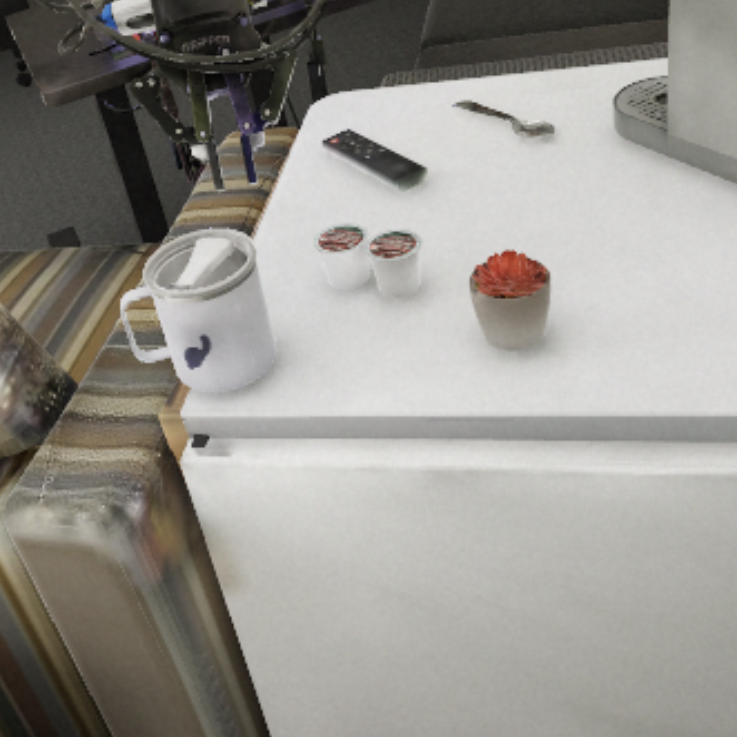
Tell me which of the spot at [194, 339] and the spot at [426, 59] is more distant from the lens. I think the spot at [426, 59].
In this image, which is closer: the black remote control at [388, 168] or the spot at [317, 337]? The spot at [317, 337] is closer.
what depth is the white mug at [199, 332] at I'd say 0.739 m.
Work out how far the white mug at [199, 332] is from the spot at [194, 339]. Approximately 0.008 m.
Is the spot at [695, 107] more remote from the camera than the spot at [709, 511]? yes
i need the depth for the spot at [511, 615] About 0.818 m.
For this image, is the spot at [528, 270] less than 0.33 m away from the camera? no
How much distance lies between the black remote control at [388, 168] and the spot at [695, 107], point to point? Roughly 0.297 m.
